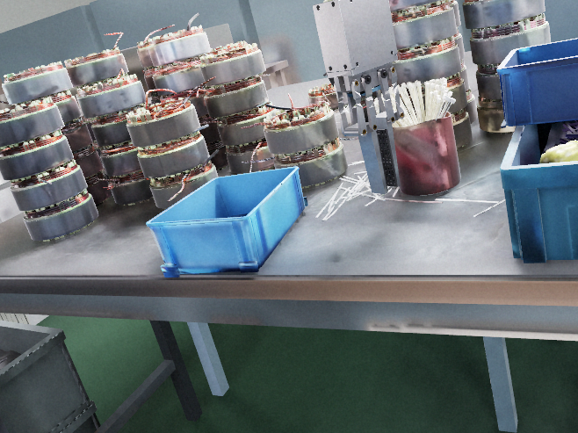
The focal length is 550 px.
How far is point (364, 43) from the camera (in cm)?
60.0
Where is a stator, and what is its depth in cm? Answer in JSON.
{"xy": [10, 119], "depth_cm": 90.6}
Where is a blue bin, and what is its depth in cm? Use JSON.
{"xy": [209, 238], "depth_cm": 65.3}
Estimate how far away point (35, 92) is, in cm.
102.4
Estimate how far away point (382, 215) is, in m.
0.711
